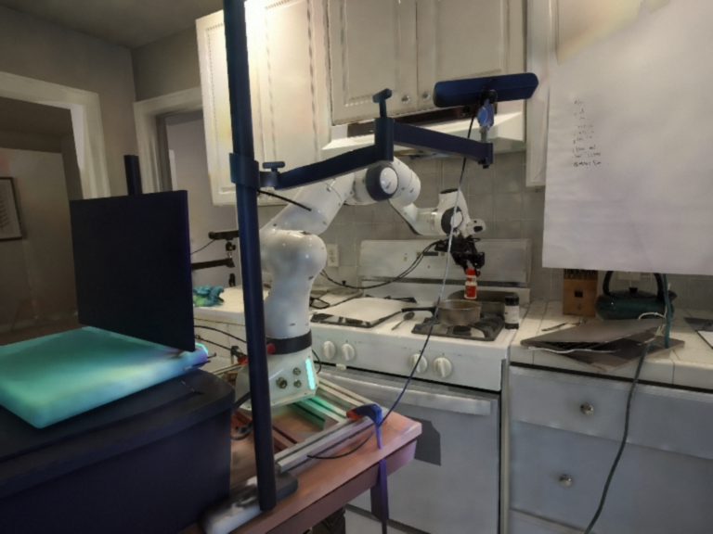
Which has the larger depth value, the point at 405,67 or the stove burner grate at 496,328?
point at 405,67

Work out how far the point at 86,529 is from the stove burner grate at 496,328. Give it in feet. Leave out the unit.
3.7

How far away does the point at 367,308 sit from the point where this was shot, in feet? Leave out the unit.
5.1

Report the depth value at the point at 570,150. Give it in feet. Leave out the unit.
4.2

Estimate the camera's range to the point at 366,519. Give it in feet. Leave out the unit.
4.6

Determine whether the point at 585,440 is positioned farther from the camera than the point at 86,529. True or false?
True

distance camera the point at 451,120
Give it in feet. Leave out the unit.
4.7

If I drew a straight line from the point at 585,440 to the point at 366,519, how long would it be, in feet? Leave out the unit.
2.6

